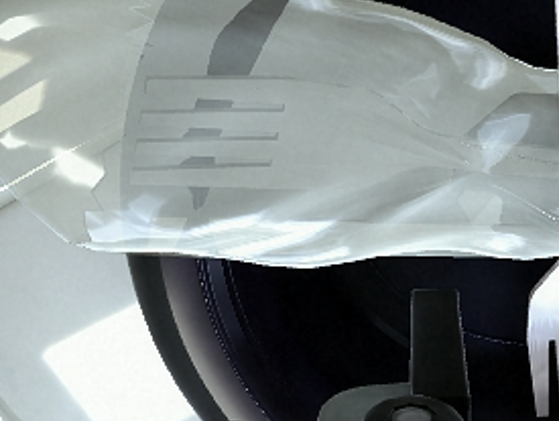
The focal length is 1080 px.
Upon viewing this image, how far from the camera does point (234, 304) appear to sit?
9.67 inches

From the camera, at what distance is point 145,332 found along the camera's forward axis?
1.014 ft

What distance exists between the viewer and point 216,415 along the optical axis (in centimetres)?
25.3

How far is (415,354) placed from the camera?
0.142 metres

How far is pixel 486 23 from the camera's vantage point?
26.0 centimetres

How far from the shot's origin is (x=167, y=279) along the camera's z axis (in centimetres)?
23.9
